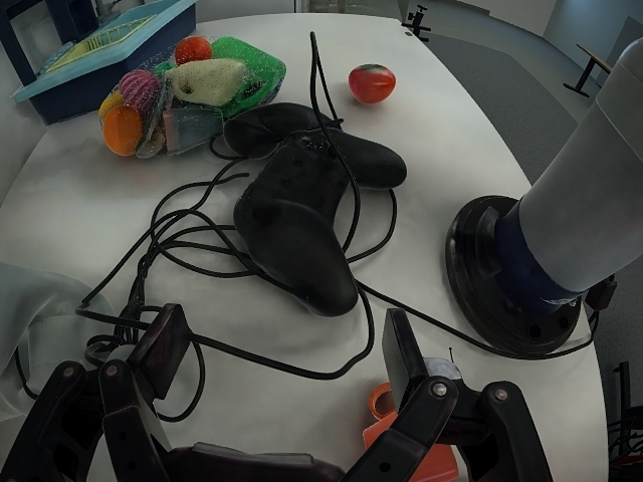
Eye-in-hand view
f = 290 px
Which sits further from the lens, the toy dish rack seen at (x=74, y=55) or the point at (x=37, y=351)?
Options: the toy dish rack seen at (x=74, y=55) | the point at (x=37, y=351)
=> the toy dish rack seen at (x=74, y=55)
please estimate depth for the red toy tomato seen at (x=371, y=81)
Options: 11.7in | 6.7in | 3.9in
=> 11.7in
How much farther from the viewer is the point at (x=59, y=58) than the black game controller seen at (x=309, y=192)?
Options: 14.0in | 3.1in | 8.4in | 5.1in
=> 3.1in
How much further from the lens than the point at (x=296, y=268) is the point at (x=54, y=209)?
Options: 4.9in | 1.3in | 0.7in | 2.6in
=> 2.6in
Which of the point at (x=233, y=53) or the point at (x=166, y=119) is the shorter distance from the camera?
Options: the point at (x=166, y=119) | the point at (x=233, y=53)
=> the point at (x=166, y=119)
